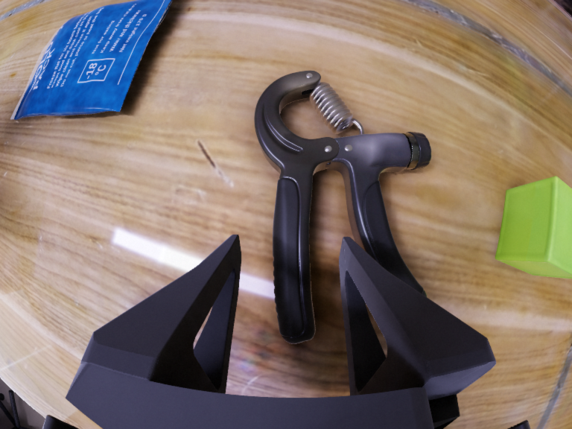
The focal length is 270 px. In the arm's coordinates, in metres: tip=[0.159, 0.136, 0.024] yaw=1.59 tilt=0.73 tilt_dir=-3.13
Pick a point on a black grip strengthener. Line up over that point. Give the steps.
Black grip strengthener: at (364, 209)
Where the gripper would land: (290, 246)
Gap right in the picture ≈ 0.038 m
Gap up in the picture ≈ 0.018 m
Picture right, in the arm's axes = (cos(yaw), sin(yaw)) = (cos(1.59), sin(1.59)) = (-0.019, 1.000)
Picture up, in the arm's axes = (-sin(yaw), cos(yaw)) = (-1.000, -0.019)
Move = gap right · picture right + gap up · picture up = 0.038 · (-0.019, 1.000) + 0.018 · (-1.000, -0.019) = (-0.019, 0.038) m
Goal = tip + move = (0.159, 0.136) + (-0.019, 0.038) = (0.140, 0.174) m
Distance to move = √((-0.019)² + 0.038²) = 0.042 m
Lined up before moving (within 0.02 m)? 0.042 ≥ 0.02, so no
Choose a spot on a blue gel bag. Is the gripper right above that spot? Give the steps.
Blue gel bag: at (100, 41)
Where the gripper would land: (290, 246)
Gap right in the picture ≈ -0.154 m
Gap up in the picture ≈ 0.153 m
Picture right, in the arm's axes = (cos(yaw), sin(yaw)) = (cos(1.59), sin(1.59)) = (-0.019, 1.000)
Picture up, in the arm's axes = (-sin(yaw), cos(yaw)) = (-1.000, -0.019)
Move = gap right · picture right + gap up · picture up = -0.154 · (-0.019, 1.000) + 0.153 · (-1.000, -0.019) = (-0.150, -0.157) m
Goal = tip + move = (0.159, 0.136) + (-0.150, -0.157) = (0.009, -0.021) m
Distance to move = √((-0.150)² + (-0.157)²) = 0.217 m
Lined up (within 0.02 m)? 0.217 ≥ 0.02, so no
